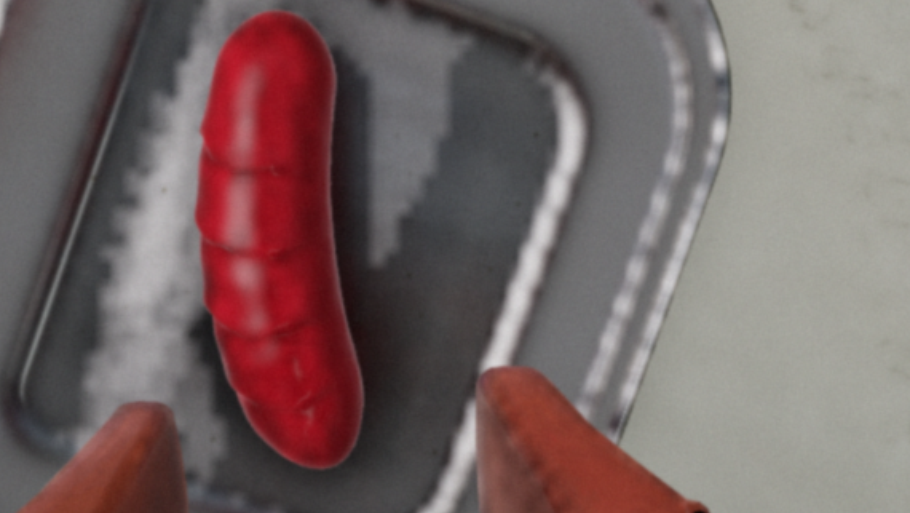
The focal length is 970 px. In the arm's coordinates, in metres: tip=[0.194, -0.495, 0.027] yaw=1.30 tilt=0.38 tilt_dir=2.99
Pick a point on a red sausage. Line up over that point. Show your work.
Red sausage: pixel (281, 141)
Spot straight below the gripper: (348, 367)
Gap right in the image ≈ -0.011 m
Gap up in the image ≈ 0.047 m
Image right, in the arm's axes = (cos(yaw), sin(yaw)) = (cos(1.30), sin(1.30)) = (0.267, 0.964)
Image up, in the arm's axes = (-sin(yaw), cos(yaw)) = (-0.964, 0.267)
Move = gap right × image right + gap up × image up = -0.011 × (0.267, 0.964) + 0.047 × (-0.964, 0.267) = (-0.048, 0.002) m
New position = tip + move = (0.194, -0.495) + (-0.048, 0.002) = (0.146, -0.493) m
Distance to move = √((-0.048)² + 0.002²) = 0.048 m
Lined up already (within 0.02 m)? 0.048 ≥ 0.02, so no
